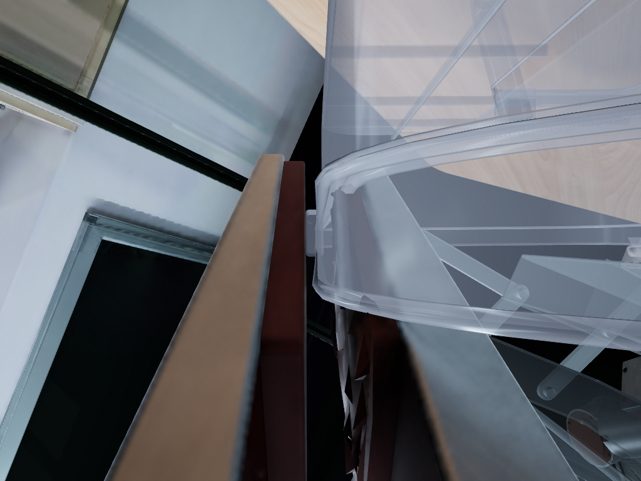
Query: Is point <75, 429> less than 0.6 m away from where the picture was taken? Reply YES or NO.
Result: NO
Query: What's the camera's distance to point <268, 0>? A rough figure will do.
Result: 0.4 m
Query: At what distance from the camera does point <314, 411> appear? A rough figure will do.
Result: 1.9 m
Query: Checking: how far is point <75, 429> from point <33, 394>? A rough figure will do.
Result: 0.2 m
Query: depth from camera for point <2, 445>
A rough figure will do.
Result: 1.3 m
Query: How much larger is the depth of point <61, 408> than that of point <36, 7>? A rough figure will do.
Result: 0.4 m
